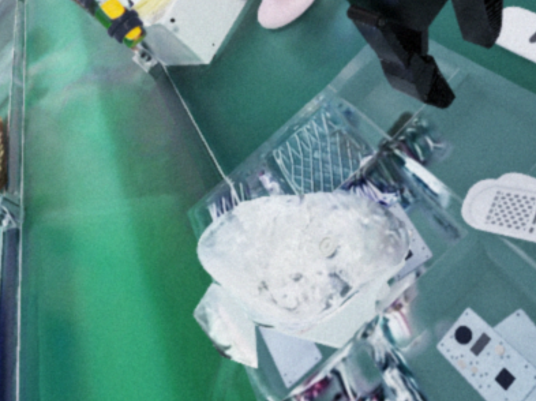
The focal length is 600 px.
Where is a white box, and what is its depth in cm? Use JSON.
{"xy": [195, 6], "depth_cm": 86.4}
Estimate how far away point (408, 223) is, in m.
0.48
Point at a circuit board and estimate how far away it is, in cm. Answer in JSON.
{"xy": [479, 363], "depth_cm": 37.1}
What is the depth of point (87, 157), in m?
1.04
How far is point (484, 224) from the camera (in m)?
0.40
